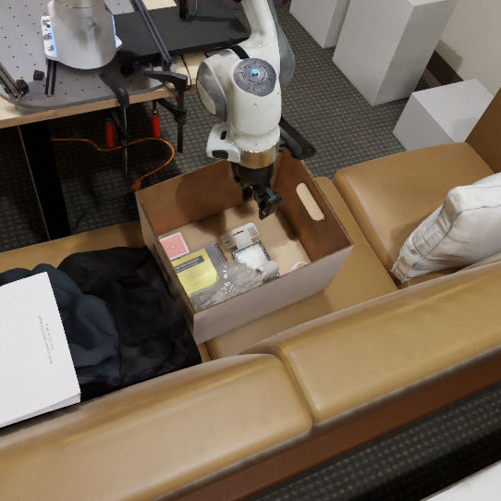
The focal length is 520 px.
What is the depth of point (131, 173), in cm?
214.9
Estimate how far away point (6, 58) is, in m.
1.266
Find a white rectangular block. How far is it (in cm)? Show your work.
Location: (377, 61)
Endpoints: (346, 14), (431, 56)
Size in the image = √((431 − 346)² + (56 − 14)²) = 95 px
Actual size ≈ 45.3 cm
Depth = focal length × actual size ÷ size in the image = 520 × 45.3 ÷ 95 = 248.0 cm
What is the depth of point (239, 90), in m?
0.813
